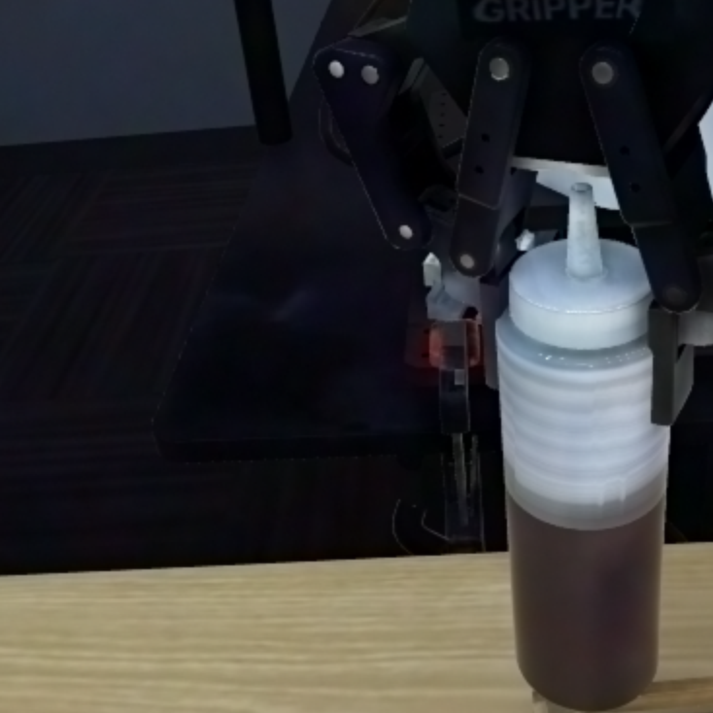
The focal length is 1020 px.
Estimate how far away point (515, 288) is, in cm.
26.8
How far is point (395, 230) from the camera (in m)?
0.280
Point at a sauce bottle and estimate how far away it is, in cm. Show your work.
Pixel: (579, 612)
Edge pixels: (507, 511), (665, 502)
Size in pixels = sqrt((665 - 507)^2 + (511 - 502)^2) = 158 px
Physical size ≈ 4.6 cm
Distance from the camera = focal length * physical size / size in pixels = 1020 * 4.6 / 158 = 29.7 cm
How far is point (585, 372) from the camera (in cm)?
25.9
